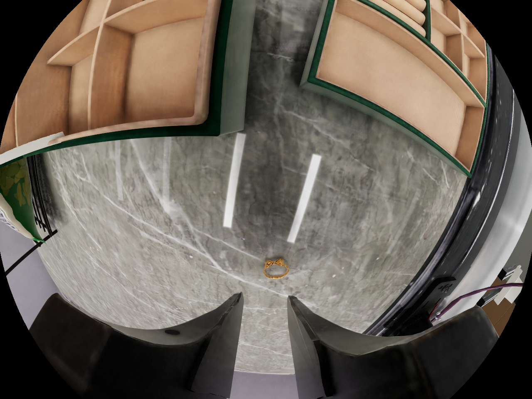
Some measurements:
What would it take, sideways and vertically, for the arm to point at the surface at 245,27? Round it. Answer: Left by 0.01 m, up by 0.15 m
side-to-side offset of the surface at 420,142 from fingertips
Round it. Answer: Right by 0.11 m
Move the end effector until it points at the surface at 294,199 — how far in each direction, sideways and vertical? Round it. Answer: Right by 0.02 m, up by 0.05 m
The surface at 245,27 is how far from the camera? Round it. Answer: 0.06 m
What is the remaining forward travel for the fingers to reach the surface at 294,199? Round it. Answer: 0.03 m
From the gripper's perspective, how far above or below its aim is the surface at 420,142? Round it. Answer: Up by 0.10 m
